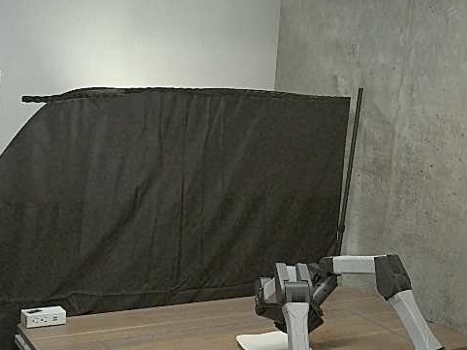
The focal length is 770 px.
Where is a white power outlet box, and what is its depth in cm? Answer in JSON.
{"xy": [56, 318], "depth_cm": 267.2}
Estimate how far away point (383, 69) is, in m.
3.20
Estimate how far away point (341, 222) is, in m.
3.36
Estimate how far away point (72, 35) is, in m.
3.40
